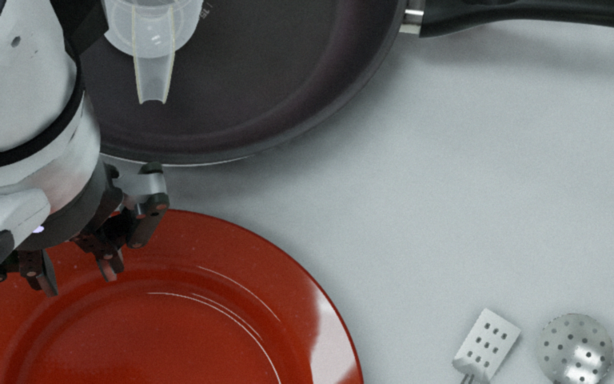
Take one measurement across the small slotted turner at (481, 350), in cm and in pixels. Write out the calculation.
Physical size ≈ 2.7 cm
Edges: (464, 340), (501, 362)
Size in the image = √((501 - 464)² + (362 - 340)²) = 43 px
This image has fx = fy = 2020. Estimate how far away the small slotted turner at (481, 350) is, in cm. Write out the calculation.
Distance from the camera = focal length · physical size / size in the image = 2020 · 2.7 / 43 = 126.8 cm
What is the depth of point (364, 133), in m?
1.357
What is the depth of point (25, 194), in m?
0.971
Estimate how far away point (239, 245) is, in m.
1.278
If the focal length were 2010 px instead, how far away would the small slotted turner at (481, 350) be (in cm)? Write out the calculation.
Distance from the camera = focal length · physical size / size in the image = 2010 · 2.7 / 43 = 126.2 cm
